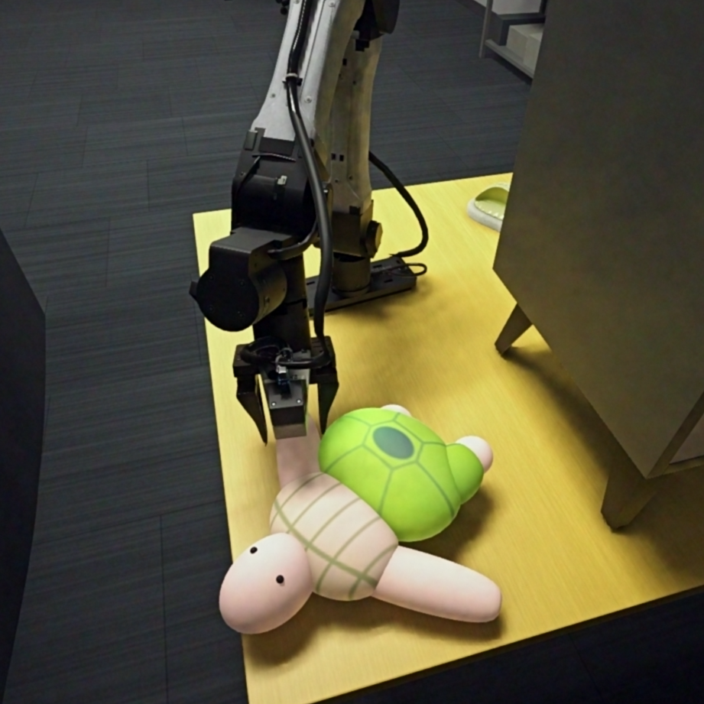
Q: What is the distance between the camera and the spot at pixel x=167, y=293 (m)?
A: 2.04 m.
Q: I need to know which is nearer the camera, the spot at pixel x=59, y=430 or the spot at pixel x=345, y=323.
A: The spot at pixel x=345, y=323.
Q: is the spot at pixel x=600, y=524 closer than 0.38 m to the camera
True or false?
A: False.
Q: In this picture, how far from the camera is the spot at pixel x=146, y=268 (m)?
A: 2.15 m.
